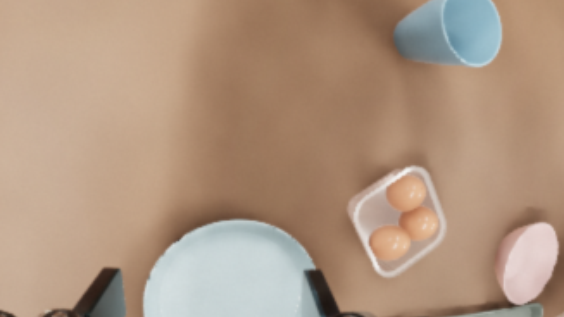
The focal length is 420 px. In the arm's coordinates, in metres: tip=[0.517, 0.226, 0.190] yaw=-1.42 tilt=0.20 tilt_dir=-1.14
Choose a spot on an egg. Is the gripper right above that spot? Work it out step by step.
Egg: pixel (401, 192)
Where the gripper would land: (180, 178)
Gap right in the picture ≈ 0.224 m
Gap up in the picture ≈ -0.016 m
Picture right, in the arm's axes = (cos(yaw), sin(yaw)) = (cos(-1.42), sin(-1.42)) = (0.150, -0.989)
Picture up, in the arm's axes = (-sin(yaw), cos(yaw)) = (0.989, 0.150)
Move = gap right * picture right + gap up * picture up = 0.224 * (0.150, -0.989) + (-0.016) * (0.989, 0.150) = (0.018, -0.224) m
Target = tip + move = (0.517, 0.226) + (0.018, -0.224) = (0.535, 0.002) m
Length of the move = sqrt(0.018^2 + (-0.224)^2) = 0.225 m
Lined up (within 0.02 m)? 0.225 >= 0.02, so no
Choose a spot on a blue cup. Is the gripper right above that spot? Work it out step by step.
Blue cup: pixel (459, 31)
Where the gripper would land: (180, 178)
Gap right in the picture ≈ 0.295 m
Gap up in the picture ≈ 0.157 m
Picture right, in the arm's axes = (cos(yaw), sin(yaw)) = (cos(-1.42), sin(-1.42)) = (0.150, -0.989)
Picture up, in the arm's axes = (-sin(yaw), cos(yaw)) = (0.989, 0.150)
Move = gap right * picture right + gap up * picture up = 0.295 * (0.150, -0.989) + 0.157 * (0.989, 0.150) = (0.200, -0.268) m
Target = tip + move = (0.517, 0.226) + (0.200, -0.268) = (0.717, -0.042) m
Length of the move = sqrt(0.200^2 + (-0.268)^2) = 0.334 m
Lined up (within 0.02 m)? 0.334 >= 0.02, so no
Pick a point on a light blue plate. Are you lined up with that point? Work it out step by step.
Light blue plate: pixel (218, 278)
Where the gripper would land: (180, 178)
Gap right in the picture ≈ 0.035 m
Gap up in the picture ≈ -0.105 m
Picture right, in the arm's axes = (cos(yaw), sin(yaw)) = (cos(-1.42), sin(-1.42)) = (0.150, -0.989)
Picture up, in the arm's axes = (-sin(yaw), cos(yaw)) = (0.989, 0.150)
Move = gap right * picture right + gap up * picture up = 0.035 * (0.150, -0.989) + (-0.105) * (0.989, 0.150) = (-0.099, -0.050) m
Target = tip + move = (0.517, 0.226) + (-0.099, -0.050) = (0.418, 0.176) m
Length of the move = sqrt((-0.099)^2 + (-0.050)^2) = 0.111 m
Lined up (within 0.02 m)? 0.111 >= 0.02, so no
